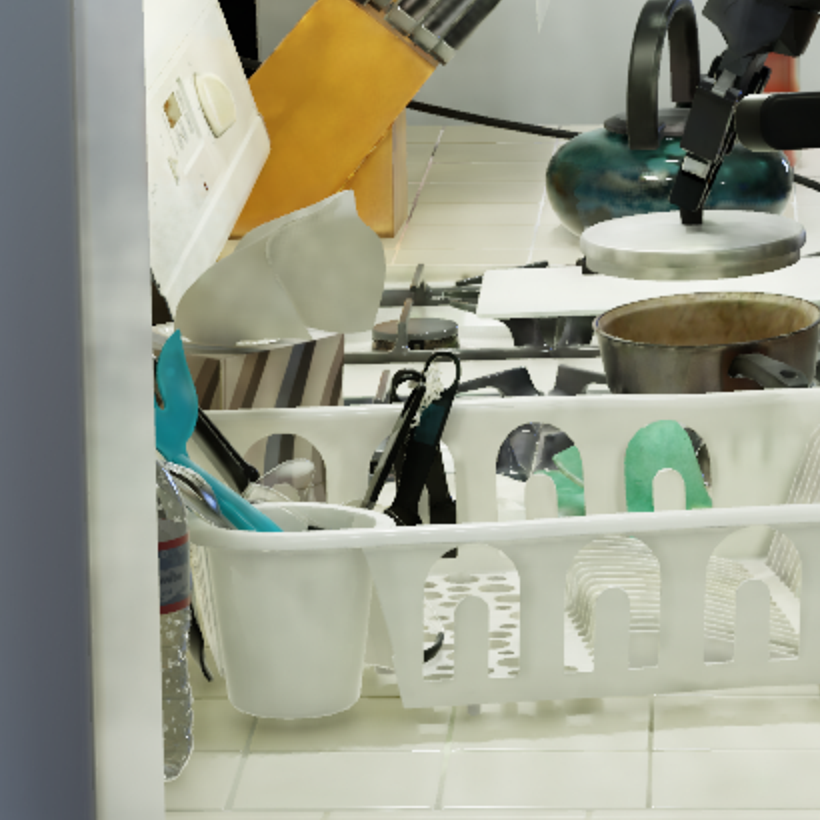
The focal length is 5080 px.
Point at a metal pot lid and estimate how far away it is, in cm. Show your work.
Position in the image: (721, 249)
Edges: (580, 247), (805, 232)
Apparent size = √((805 − 580)² + (247 − 232)²) = 225 px
Physical size ≈ 15.4 cm
Depth = focal length × physical size ÷ apparent size = 5080 × 15.4 ÷ 225 = 347.7 cm
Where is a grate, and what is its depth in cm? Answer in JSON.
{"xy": [449, 297], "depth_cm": 397.3}
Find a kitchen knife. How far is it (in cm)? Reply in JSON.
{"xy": [461, 27], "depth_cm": 425.3}
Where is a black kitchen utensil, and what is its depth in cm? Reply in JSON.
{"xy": [421, 425], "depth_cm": 310.4}
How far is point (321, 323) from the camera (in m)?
3.22
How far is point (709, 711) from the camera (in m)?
2.86
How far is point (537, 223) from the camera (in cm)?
434.4
